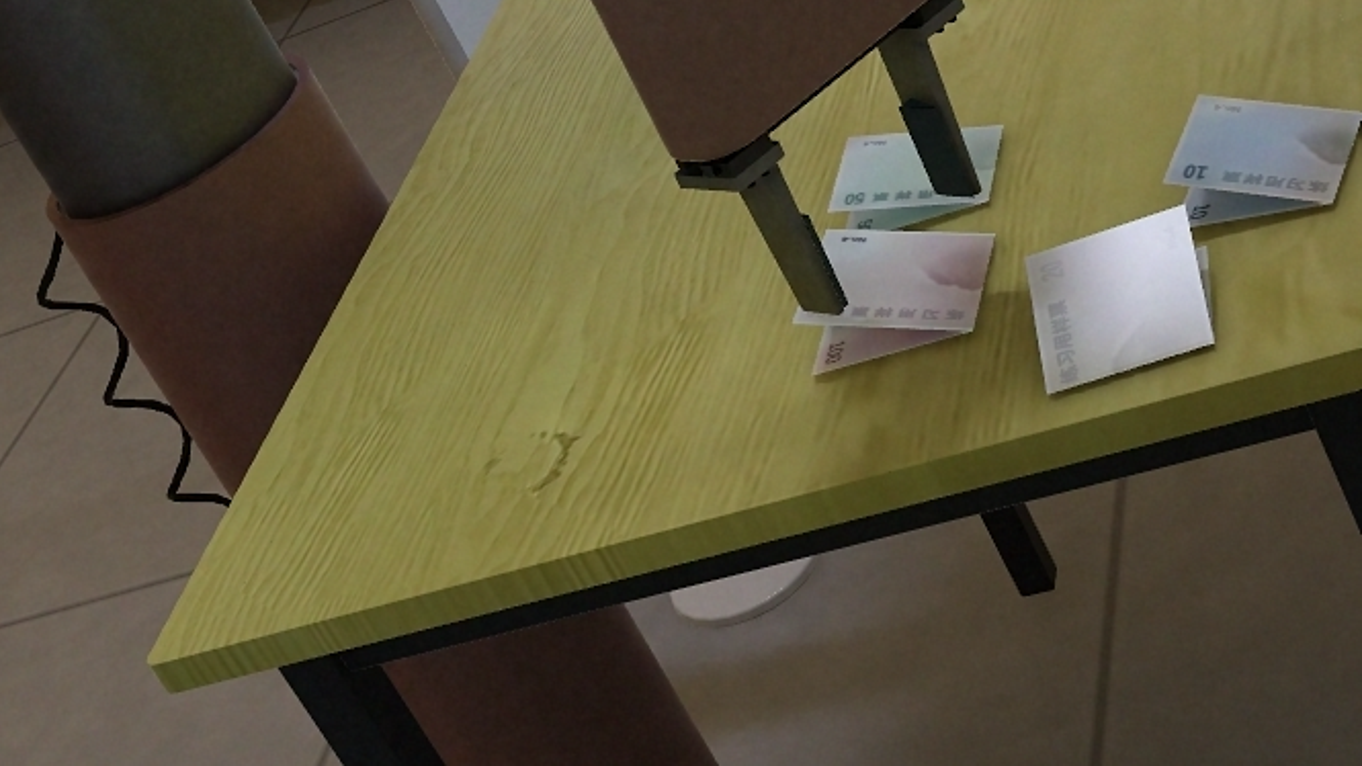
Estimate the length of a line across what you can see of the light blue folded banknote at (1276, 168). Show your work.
Real size ≈ 6.7 cm
Edge pixels: (1171, 158), (1341, 175)
Size in the image = √((1341 - 1171)² + (175 - 158)²) = 171 px
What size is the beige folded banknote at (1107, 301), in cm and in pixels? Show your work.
Real size ≈ 7.1 cm
Edge pixels: (1036, 324), (1208, 271)
Size in the image = √((1208 - 1036)² + (324 - 271)²) = 180 px
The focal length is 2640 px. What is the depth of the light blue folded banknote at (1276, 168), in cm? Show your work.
Depth = focal length · real size / size in the image = 2640 · 6.7 / 171 = 103.4 cm
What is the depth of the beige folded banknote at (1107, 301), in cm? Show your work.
Depth = focal length · real size / size in the image = 2640 · 7.1 / 180 = 104.1 cm
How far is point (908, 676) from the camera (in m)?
2.197
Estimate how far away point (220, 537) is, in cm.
125.7
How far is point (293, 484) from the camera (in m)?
1.267
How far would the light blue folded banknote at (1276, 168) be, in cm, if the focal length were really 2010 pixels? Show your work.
Depth = focal length · real size / size in the image = 2010 · 6.7 / 171 = 78.8 cm
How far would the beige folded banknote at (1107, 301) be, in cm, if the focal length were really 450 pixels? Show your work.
Depth = focal length · real size / size in the image = 450 · 7.1 / 180 = 17.8 cm
